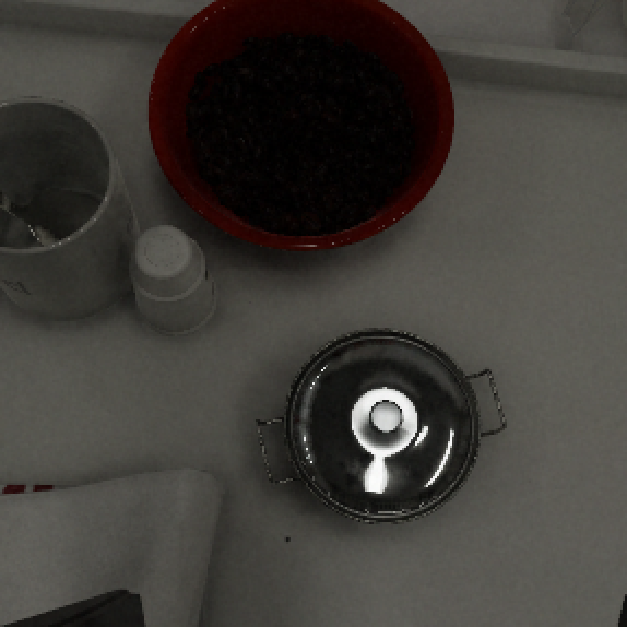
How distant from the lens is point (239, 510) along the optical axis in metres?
0.483

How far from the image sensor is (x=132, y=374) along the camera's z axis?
0.503 m

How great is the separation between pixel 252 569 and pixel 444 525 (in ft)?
0.335

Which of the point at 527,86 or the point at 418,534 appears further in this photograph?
the point at 527,86

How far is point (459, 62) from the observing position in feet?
1.813

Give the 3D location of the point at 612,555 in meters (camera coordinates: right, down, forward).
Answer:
(0.157, 0.127, 0.481)

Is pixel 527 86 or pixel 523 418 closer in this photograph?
pixel 523 418

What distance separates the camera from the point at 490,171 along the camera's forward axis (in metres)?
0.550

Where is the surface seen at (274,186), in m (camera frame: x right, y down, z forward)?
(-0.022, -0.070, 0.519)

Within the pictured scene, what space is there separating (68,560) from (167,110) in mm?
236

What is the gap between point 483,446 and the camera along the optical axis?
1.630ft

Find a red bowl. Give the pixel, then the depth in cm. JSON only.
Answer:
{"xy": [215, 38], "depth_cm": 52.1}

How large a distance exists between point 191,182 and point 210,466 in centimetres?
14.9

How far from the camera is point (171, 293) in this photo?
462 millimetres

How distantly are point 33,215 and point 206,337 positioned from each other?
0.361ft

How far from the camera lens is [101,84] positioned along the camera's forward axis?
22.02 inches

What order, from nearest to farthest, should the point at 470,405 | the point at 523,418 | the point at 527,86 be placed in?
the point at 470,405
the point at 523,418
the point at 527,86

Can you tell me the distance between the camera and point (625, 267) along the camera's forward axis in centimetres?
53.2
